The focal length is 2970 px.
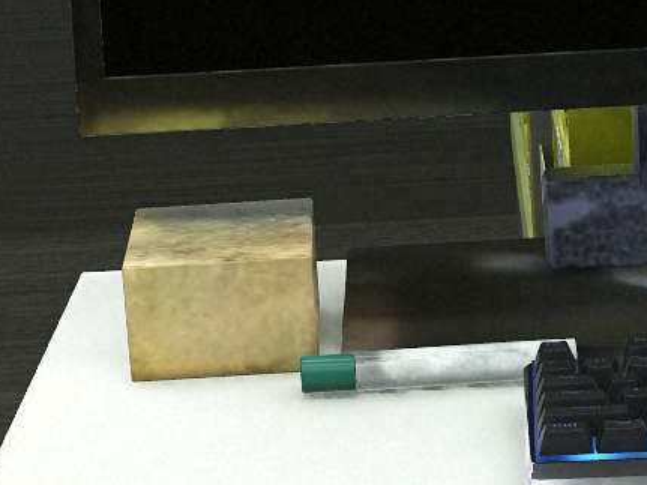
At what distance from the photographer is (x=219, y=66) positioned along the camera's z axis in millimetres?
1375

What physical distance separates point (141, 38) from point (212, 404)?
6.78 inches

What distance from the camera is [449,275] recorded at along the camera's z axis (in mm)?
1512

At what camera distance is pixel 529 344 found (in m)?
1.374

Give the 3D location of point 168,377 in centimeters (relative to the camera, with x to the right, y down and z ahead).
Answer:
(-7.4, 6.4, 141.4)

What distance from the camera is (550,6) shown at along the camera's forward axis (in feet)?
4.505

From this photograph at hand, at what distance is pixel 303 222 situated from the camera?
1456 millimetres

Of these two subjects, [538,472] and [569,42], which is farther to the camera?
[569,42]

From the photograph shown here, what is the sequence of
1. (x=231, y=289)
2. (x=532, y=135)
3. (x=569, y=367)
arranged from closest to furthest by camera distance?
(x=569, y=367), (x=231, y=289), (x=532, y=135)

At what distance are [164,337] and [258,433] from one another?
98 mm

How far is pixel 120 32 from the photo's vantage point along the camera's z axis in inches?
53.88

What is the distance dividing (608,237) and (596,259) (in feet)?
0.041

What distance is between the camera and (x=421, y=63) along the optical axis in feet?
4.514

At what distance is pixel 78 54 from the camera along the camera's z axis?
53.87 inches

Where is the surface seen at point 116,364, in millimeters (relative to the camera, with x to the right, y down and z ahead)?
(-101, 59, 1446)

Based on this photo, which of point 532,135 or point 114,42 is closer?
point 114,42

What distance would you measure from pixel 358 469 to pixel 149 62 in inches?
8.85

